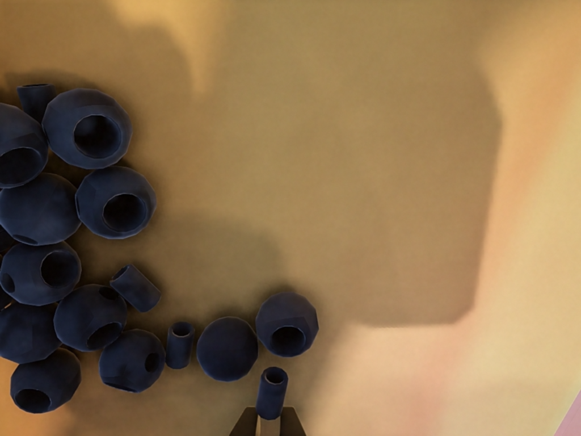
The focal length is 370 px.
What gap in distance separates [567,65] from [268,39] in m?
0.074

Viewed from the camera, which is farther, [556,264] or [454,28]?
[556,264]

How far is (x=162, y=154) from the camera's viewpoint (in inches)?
3.80

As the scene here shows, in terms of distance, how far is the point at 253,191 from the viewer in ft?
0.331

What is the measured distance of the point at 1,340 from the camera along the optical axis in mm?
95

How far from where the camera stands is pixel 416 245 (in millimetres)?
108

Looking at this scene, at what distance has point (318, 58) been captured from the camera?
8.9cm

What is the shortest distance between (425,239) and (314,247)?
0.106ft

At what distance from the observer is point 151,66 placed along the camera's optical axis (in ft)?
0.291

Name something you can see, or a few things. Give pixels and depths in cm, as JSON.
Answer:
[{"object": "bead", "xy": [85, 114], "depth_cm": 7.6}]

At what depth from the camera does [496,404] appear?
0.132 m

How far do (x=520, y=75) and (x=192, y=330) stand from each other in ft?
0.368

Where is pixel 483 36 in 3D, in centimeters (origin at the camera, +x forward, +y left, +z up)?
(8.8, -4.6, 4.3)

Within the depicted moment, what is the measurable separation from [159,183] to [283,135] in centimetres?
3.6

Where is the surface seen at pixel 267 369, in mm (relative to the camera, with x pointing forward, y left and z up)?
(104, 6, -43)

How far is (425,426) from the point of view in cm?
13.5

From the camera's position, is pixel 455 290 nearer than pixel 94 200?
No
